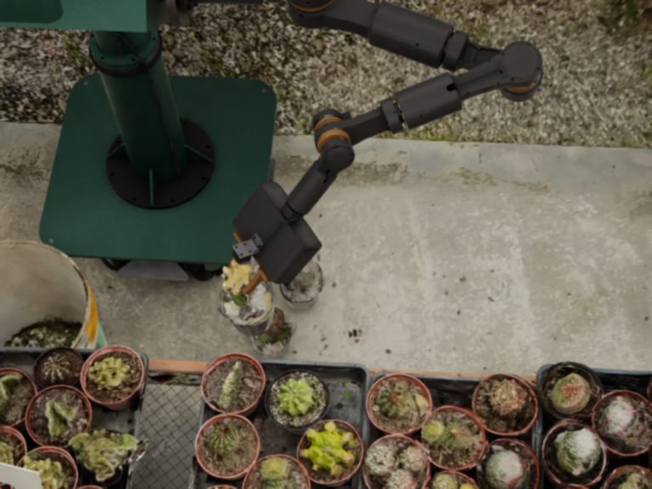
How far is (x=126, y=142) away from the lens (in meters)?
2.402

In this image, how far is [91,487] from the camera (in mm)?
1659

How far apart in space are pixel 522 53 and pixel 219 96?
1130mm

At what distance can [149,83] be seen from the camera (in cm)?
220.8

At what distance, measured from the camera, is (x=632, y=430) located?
163.4 cm

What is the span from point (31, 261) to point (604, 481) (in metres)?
1.338

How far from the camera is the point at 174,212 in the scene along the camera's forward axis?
249.0cm

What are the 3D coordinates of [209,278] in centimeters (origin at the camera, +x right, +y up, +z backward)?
(-27.6, -7.9, -262.3)

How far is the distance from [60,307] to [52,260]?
9.31 inches

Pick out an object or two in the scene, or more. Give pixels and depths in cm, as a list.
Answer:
- black pot (308, 404): 169.4 cm

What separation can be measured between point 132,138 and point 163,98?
0.134m

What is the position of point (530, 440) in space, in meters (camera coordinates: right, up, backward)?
(0.313, -0.300, -1.705)

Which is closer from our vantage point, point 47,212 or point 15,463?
point 15,463

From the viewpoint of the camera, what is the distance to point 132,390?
1.741m

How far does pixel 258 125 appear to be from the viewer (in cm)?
259.6

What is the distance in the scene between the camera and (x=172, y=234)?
2.463m

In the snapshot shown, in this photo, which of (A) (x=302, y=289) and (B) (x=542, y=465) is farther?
(A) (x=302, y=289)
